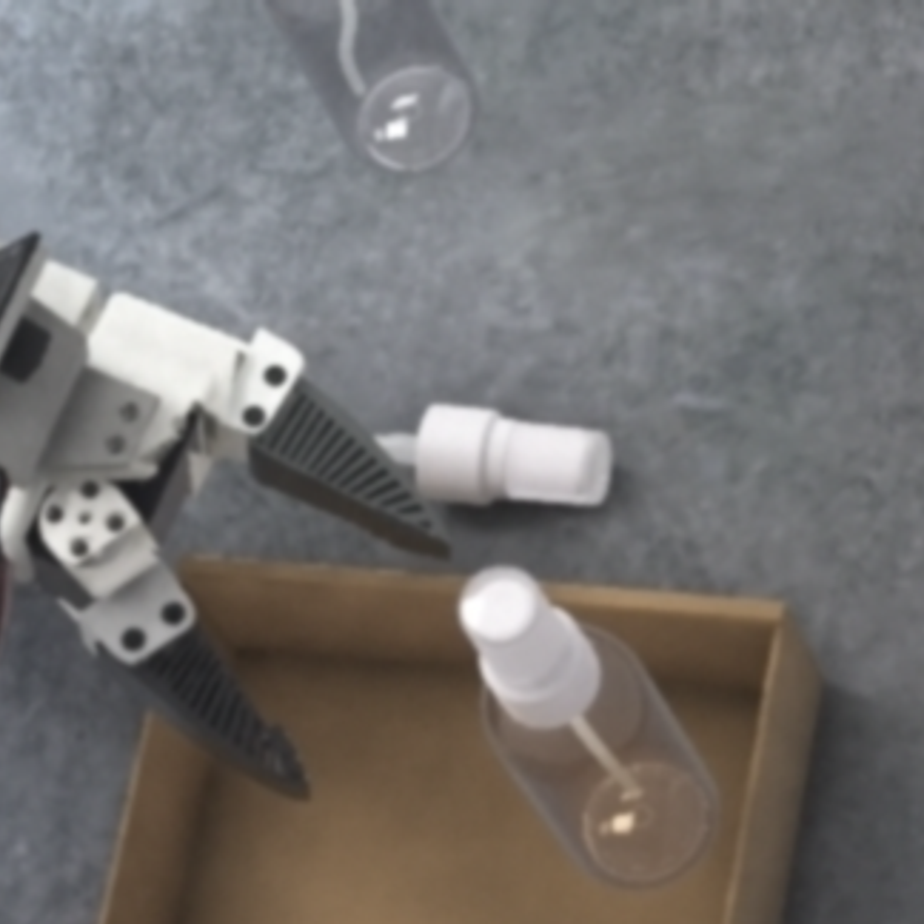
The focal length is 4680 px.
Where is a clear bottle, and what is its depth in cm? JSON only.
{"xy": [634, 831], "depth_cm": 106.9}
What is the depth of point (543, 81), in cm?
120.7
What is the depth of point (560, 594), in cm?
109.3
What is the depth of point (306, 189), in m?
1.213
